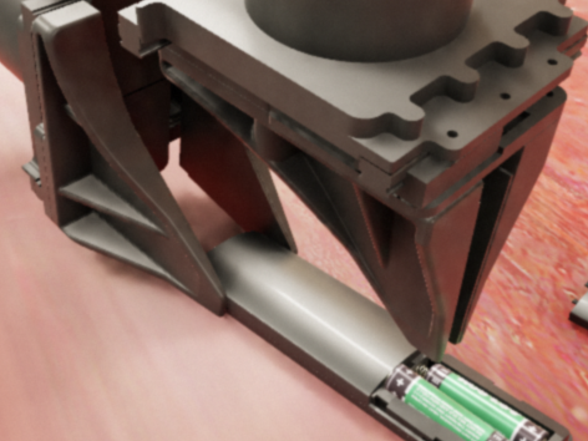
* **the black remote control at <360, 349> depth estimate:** 0.28m
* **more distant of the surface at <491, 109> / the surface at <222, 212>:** the surface at <222, 212>
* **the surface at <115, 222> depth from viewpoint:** 0.33m
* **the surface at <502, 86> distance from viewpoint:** 0.19m
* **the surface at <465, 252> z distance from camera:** 0.21m
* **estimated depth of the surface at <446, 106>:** 0.19m
